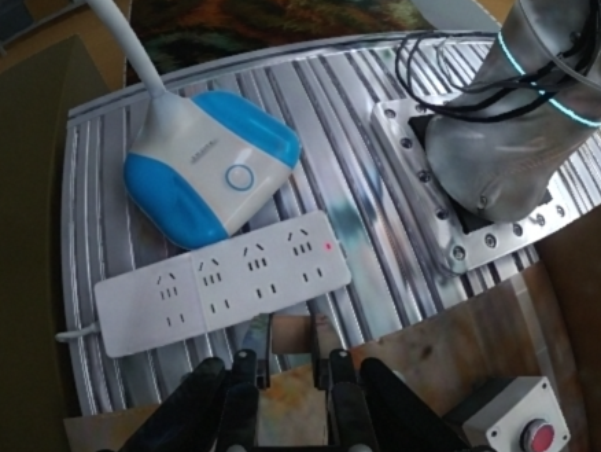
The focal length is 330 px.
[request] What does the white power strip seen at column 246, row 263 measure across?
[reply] Approximately 7.3 cm
